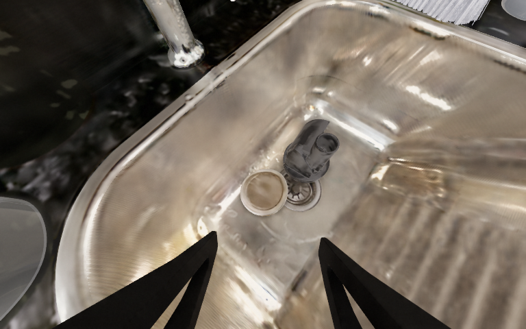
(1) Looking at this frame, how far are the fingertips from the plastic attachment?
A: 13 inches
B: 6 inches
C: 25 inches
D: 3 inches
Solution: B
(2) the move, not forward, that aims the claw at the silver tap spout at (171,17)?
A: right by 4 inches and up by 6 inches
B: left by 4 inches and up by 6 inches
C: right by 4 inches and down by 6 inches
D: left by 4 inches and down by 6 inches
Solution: B
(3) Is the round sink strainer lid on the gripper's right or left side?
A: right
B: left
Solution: B
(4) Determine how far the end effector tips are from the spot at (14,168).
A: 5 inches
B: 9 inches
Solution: B
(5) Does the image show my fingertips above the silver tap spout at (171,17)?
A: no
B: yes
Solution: A
